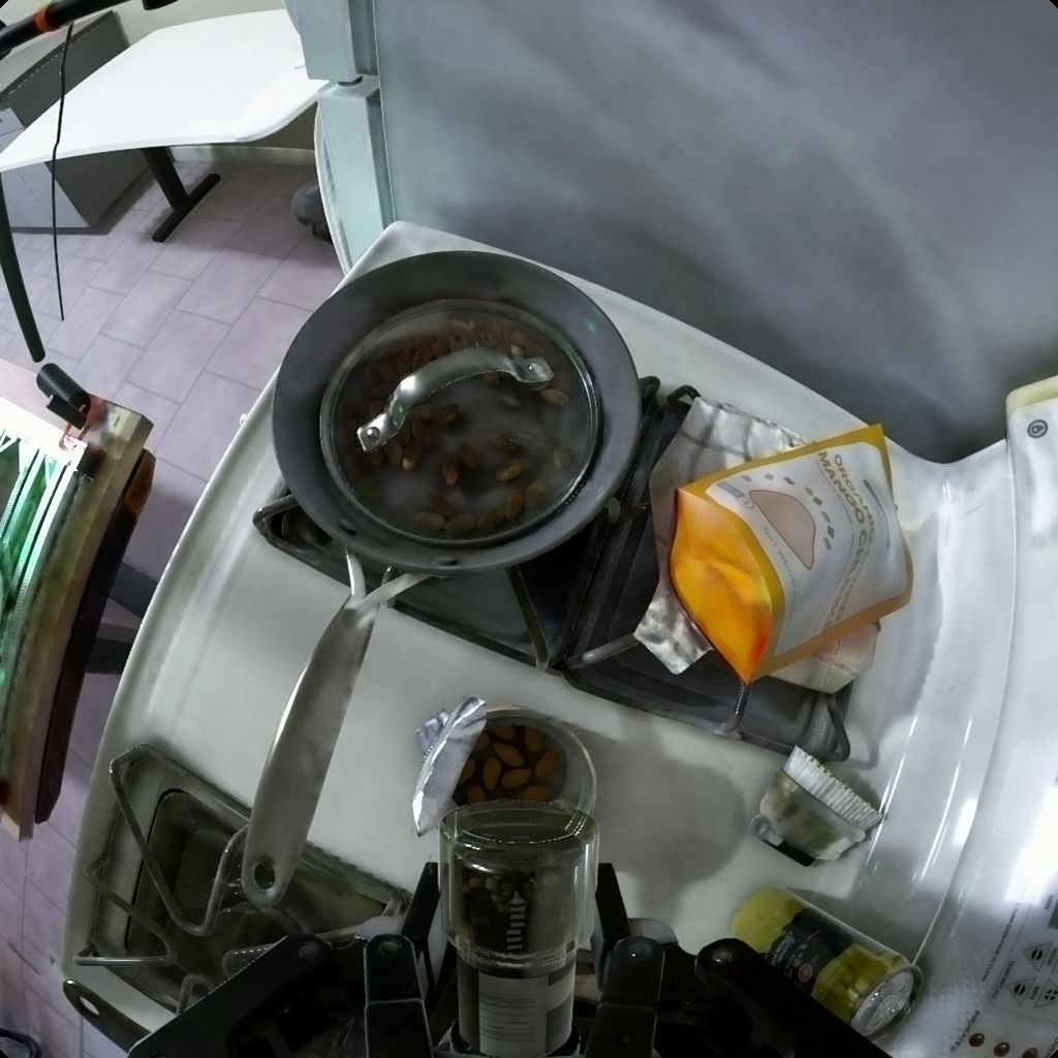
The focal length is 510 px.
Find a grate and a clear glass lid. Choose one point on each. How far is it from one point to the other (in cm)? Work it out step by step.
Grate: at (527, 610), depth ≈ 28.1 cm
Clear glass lid: at (456, 467), depth ≈ 27.5 cm
Difference in the image plane ≈ 8.7 cm
Depth difference = 28.1 - 27.5 = 0.6 cm
Straight-line distance = sqrt(difference in the image plane^2 + depth difference^2) = sqrt(8.7^2 + 0.6^2) = 8.7 cm
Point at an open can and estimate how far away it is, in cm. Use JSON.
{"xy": [452, 746], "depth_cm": 23.1}
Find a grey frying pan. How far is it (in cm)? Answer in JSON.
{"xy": [278, 800], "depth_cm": 17.3}
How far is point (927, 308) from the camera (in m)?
0.274
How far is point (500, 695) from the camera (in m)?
0.305
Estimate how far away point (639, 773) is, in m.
0.299
